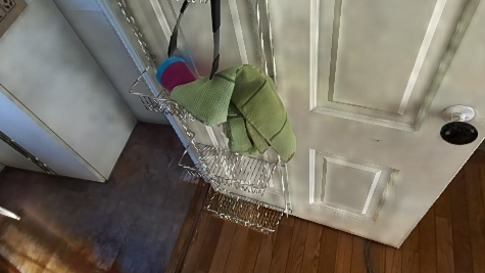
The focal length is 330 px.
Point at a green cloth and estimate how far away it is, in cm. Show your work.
Position in the image: (249, 140)
Edges: (205, 76), (295, 150)
Apparent size = sqrt((295 - 205)^2 + (150 - 76)^2) = 117 px
Real size ≈ 23.3 cm
Depth = focal length * real size / apparent size = 330 * 23.3 / 117 = 65.7 cm
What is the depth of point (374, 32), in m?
0.53
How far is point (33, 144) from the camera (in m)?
1.41
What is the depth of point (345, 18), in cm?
52.5
